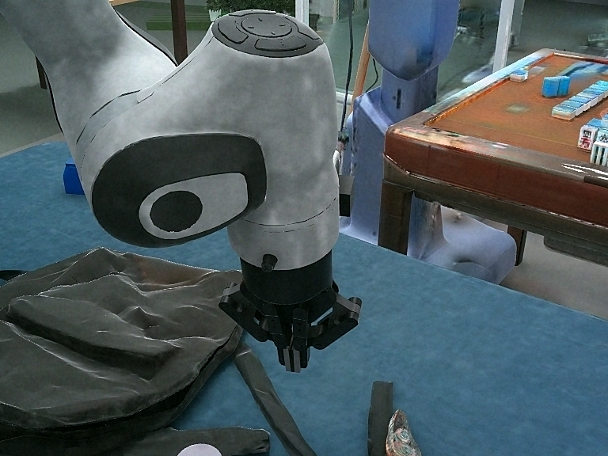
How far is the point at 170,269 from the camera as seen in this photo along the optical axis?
103.3cm

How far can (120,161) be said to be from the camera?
421mm

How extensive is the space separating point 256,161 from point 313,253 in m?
0.110

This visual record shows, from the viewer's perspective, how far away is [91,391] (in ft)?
2.406

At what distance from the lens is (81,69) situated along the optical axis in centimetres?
48.6

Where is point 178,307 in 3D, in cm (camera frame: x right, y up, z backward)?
(-16.2, -10.2, -92.0)

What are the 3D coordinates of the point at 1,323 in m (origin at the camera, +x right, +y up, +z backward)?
(-0.356, -0.112, -0.841)

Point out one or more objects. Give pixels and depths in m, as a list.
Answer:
- mahjong tile (586, 140): 1.513 m

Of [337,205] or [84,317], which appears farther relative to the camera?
[84,317]

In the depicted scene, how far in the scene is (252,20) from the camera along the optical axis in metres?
0.452

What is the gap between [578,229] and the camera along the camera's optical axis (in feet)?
4.672

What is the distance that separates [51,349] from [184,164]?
482 millimetres

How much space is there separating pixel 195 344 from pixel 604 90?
56.22 inches

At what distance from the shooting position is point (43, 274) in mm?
1005

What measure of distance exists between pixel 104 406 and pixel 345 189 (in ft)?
1.087

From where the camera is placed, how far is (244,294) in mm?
611

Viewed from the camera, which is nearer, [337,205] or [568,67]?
[337,205]

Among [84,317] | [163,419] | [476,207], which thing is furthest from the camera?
[476,207]
